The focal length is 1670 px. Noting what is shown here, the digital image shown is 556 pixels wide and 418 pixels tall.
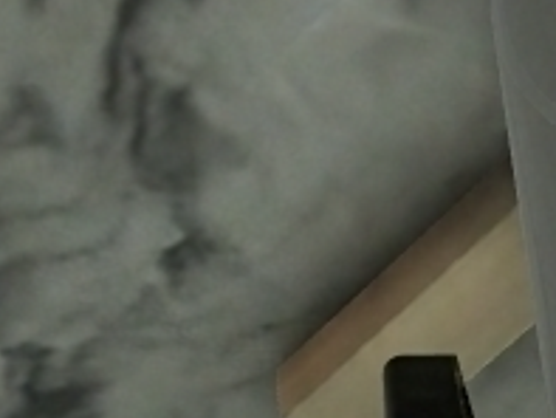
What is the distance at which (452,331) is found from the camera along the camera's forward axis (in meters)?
0.340

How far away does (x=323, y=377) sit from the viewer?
34.7cm

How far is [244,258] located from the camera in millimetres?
346

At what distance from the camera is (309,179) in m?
0.334

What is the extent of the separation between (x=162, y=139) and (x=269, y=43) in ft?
0.098

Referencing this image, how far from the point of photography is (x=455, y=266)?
329 mm

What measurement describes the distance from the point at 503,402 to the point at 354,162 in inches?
3.05

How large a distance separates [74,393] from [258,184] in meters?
0.068

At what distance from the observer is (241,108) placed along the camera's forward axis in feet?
1.059

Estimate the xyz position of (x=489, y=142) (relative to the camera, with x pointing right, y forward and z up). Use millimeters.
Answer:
(42, 331, 13)

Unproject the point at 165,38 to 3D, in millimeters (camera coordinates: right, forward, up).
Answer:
(-21, 312, 32)

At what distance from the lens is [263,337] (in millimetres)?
360

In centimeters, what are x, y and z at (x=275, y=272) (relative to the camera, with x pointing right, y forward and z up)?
(-0.1, 34.9, -1.3)

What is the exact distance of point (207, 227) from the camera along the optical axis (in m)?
0.340

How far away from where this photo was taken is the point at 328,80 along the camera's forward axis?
320 mm

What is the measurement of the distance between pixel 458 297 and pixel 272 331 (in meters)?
0.045

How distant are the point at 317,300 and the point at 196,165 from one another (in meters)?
0.044
